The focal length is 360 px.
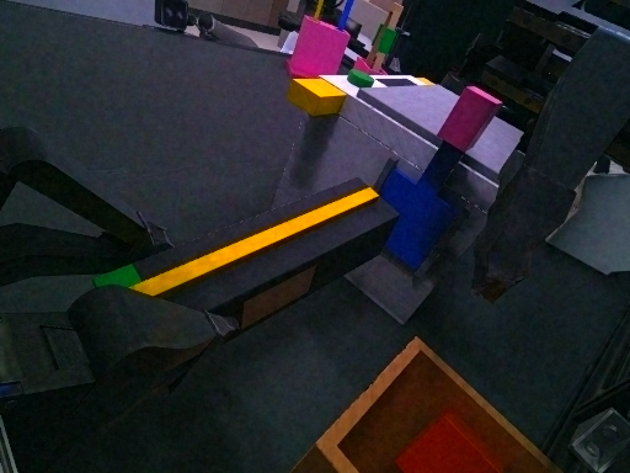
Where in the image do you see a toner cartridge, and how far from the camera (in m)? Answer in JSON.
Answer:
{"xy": [227, 267], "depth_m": 0.152}

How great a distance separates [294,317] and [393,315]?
0.082 metres

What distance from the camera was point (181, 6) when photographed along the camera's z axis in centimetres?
59.4

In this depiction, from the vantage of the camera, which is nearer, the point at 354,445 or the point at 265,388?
the point at 354,445

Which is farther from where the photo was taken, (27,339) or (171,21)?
(171,21)

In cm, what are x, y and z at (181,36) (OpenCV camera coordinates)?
(-22.8, -34.2, 61.9)

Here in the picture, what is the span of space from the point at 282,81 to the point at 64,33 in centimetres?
31.1

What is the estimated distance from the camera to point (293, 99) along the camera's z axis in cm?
23.6

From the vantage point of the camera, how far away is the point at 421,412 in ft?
0.432

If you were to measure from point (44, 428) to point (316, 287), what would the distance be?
13.5 cm

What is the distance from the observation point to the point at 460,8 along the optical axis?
2.748 feet

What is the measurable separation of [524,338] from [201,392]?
0.285 meters

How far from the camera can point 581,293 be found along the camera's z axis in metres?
0.431

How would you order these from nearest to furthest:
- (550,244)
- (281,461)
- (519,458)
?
(519,458)
(281,461)
(550,244)

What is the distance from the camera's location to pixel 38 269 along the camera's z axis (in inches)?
5.13

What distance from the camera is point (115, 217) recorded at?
134 mm

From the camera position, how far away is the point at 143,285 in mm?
136

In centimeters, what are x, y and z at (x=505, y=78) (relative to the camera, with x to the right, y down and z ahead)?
(7.6, -6.3, 14.4)

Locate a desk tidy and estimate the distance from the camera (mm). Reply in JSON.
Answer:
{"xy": [326, 58], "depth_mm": 675}
